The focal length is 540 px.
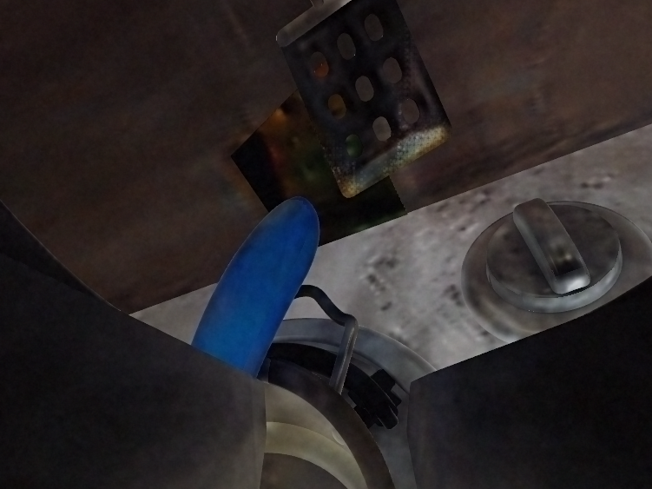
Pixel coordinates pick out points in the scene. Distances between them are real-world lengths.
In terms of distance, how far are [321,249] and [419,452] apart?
13.4 centimetres

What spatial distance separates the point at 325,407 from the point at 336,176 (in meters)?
0.053

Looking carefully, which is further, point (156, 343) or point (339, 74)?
point (339, 74)

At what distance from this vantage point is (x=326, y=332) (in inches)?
6.61

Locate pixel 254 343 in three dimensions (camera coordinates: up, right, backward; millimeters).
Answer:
(-21, -15, -114)

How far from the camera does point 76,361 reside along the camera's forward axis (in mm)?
28

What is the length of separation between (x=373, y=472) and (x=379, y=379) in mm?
51

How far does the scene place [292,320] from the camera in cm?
17.8

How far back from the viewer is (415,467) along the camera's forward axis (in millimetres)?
89

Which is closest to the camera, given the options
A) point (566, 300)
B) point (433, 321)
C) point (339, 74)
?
point (339, 74)

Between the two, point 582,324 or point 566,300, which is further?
point 566,300

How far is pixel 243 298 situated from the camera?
11.6cm

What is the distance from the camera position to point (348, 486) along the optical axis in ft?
0.411

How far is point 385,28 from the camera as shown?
0.377 ft

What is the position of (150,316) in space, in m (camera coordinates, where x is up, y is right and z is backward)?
(-0.031, -0.074, -0.230)

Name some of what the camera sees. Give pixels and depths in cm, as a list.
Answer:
- metal slotted spatula (332, 16): 11.4 cm
- blue handled utensil (276, 258): 11.8 cm
- stove knob (564, 261): 14.3 cm

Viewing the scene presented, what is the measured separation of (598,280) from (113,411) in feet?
0.459

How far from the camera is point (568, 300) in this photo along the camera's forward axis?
0.145 metres
